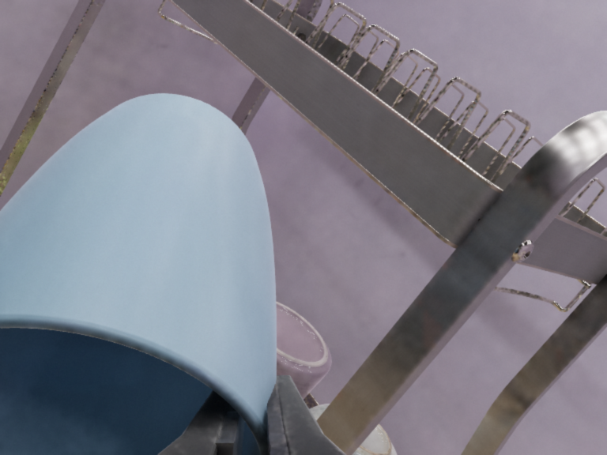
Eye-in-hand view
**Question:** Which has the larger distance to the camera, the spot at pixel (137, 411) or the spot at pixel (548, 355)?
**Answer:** The spot at pixel (548, 355).

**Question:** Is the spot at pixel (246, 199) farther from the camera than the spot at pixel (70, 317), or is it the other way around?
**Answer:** The spot at pixel (246, 199).

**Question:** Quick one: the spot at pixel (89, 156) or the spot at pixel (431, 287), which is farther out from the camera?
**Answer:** The spot at pixel (431, 287).

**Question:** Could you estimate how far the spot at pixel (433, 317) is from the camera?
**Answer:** Around 25.6 cm.

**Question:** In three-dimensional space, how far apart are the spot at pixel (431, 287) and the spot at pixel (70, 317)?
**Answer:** Around 18.2 cm.

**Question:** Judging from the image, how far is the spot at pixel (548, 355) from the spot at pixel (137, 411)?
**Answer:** Around 31.8 cm.

